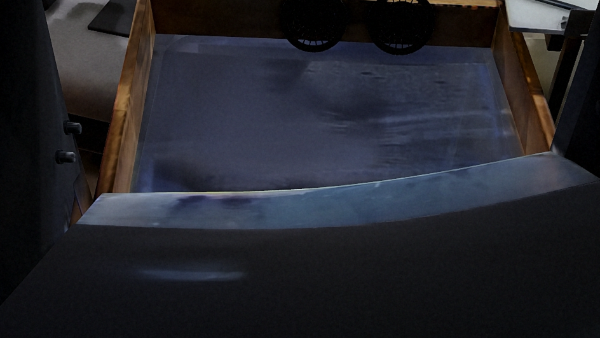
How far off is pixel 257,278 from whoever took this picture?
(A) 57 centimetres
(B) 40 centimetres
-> (A)
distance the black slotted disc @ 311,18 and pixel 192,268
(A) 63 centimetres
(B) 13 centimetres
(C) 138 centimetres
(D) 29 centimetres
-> (A)
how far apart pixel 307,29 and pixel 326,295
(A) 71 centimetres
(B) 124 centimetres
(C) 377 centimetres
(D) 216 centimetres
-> (A)
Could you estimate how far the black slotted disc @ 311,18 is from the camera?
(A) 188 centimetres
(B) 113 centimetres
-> (B)
